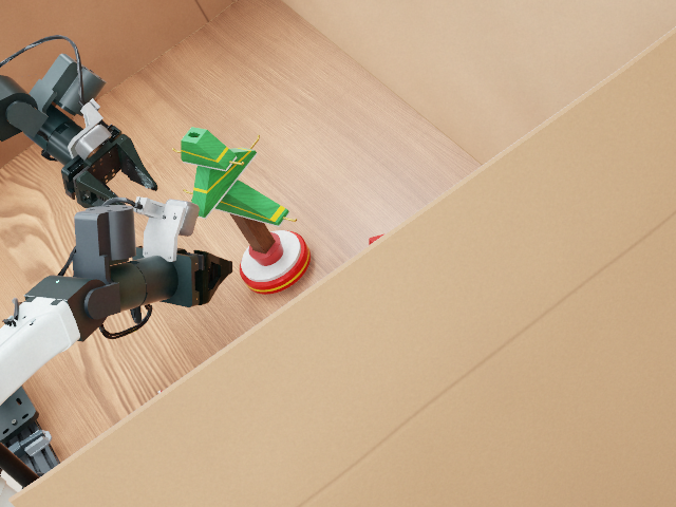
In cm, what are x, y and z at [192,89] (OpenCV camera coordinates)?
(-26.6, -30.0, 234.6)

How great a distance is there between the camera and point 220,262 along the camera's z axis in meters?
1.64

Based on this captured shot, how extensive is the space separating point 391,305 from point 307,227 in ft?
3.82

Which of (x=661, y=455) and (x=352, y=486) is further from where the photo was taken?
(x=661, y=455)

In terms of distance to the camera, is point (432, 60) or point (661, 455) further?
point (432, 60)

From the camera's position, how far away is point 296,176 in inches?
81.40

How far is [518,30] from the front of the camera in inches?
57.40

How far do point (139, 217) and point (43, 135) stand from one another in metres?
0.42

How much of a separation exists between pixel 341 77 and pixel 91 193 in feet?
2.00

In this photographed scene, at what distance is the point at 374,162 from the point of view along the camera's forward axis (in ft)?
6.62

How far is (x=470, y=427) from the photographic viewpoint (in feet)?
2.99

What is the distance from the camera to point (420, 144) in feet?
6.57

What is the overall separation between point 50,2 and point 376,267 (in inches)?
65.77

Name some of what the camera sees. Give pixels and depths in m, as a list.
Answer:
- big tree tier [263,210]: 1.793 m
- trunk [258,230]: 1.871 m
- small tree tier [198,149]: 1.747 m

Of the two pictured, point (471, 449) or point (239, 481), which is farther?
point (471, 449)

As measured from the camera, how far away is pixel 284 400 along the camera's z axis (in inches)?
31.98

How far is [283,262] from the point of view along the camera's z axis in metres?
1.90

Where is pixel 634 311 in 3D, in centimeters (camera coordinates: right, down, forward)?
(21.6, 4.2, 93.7)
